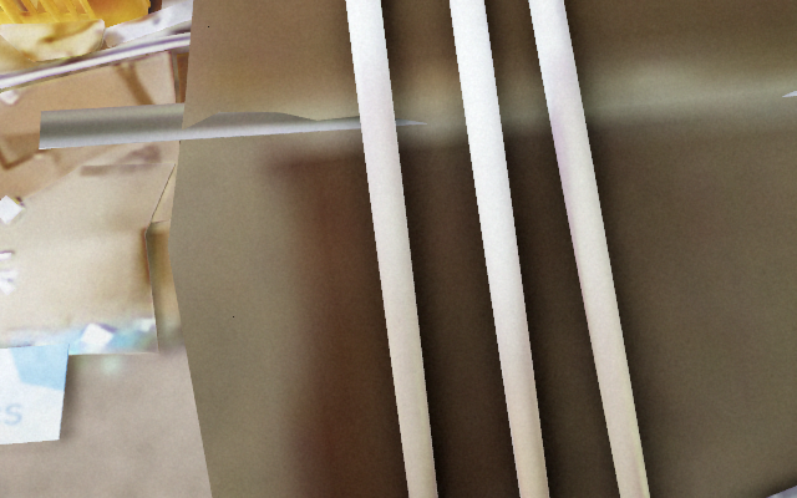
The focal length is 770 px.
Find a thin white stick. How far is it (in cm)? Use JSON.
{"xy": [543, 19], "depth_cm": 26.8}
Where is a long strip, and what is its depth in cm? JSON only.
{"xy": [69, 123], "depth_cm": 26.3}
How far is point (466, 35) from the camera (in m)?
0.261
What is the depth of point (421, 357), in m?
0.236
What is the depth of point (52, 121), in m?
0.263
